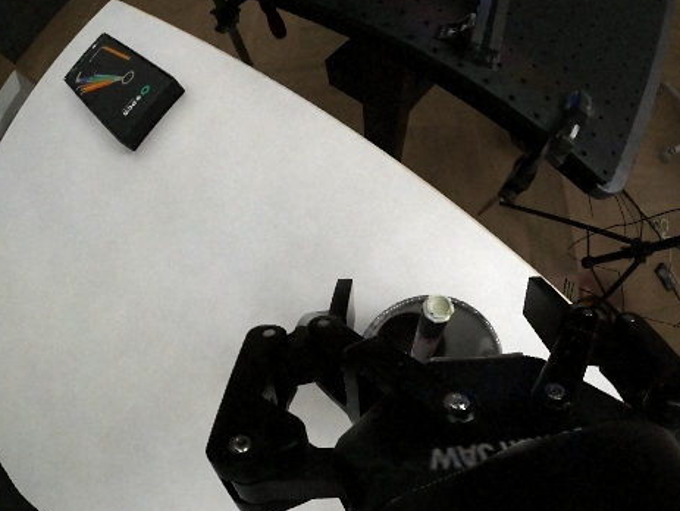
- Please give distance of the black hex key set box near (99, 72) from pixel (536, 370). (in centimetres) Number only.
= 56.9
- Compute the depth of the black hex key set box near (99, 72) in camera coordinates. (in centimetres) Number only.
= 35.7
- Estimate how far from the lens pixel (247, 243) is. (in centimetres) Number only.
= 32.6
